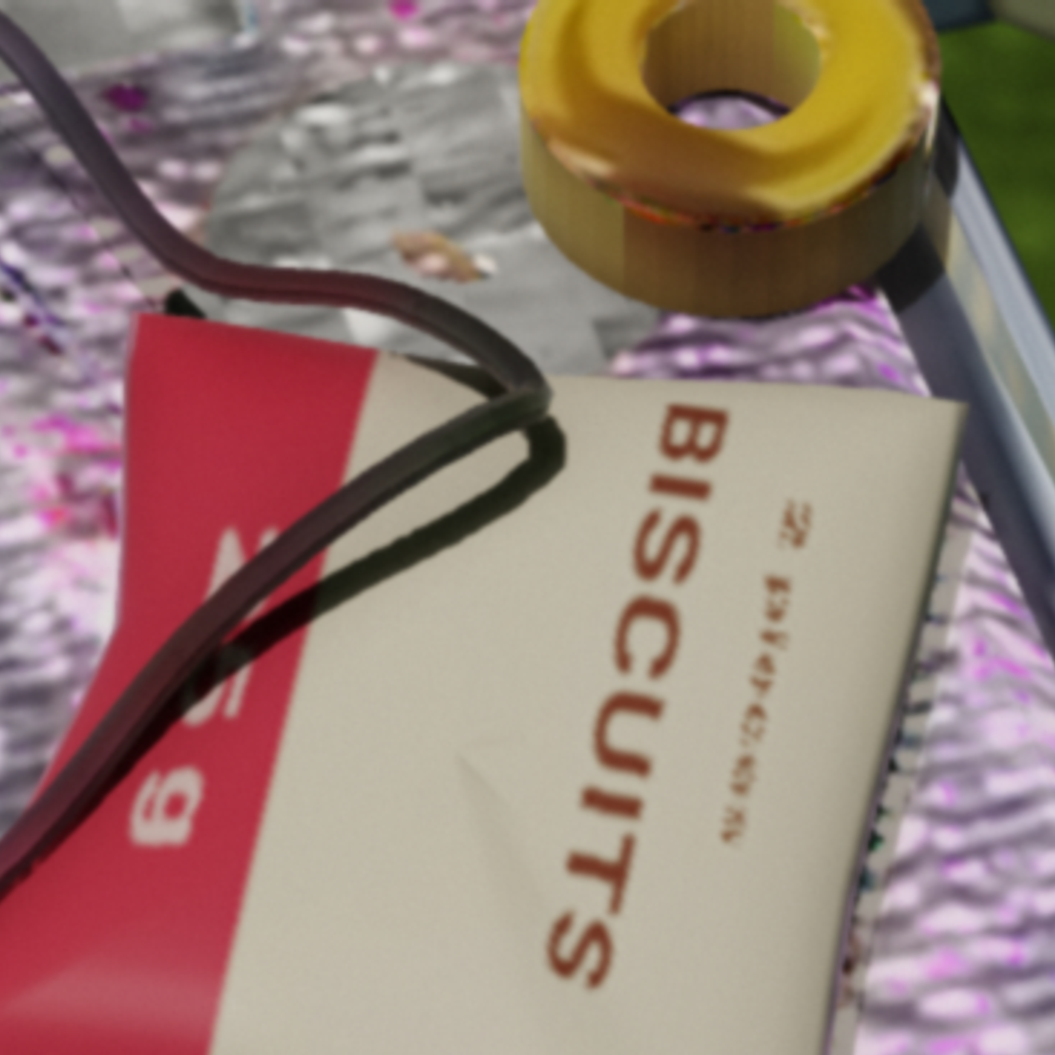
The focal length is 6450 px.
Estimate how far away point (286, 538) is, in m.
0.650
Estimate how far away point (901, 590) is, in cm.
66.7
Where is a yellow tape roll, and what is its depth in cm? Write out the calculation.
Location: (835, 199)
Opposite edges: (520, 158), (937, 158)
Span in pixels = 937 - 520 = 417 px
Physical span ≈ 4.6 cm
Distance = focal length * physical span / span in pixels = 6450 * 4.6 / 417 = 71.2 cm
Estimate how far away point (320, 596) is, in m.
0.660
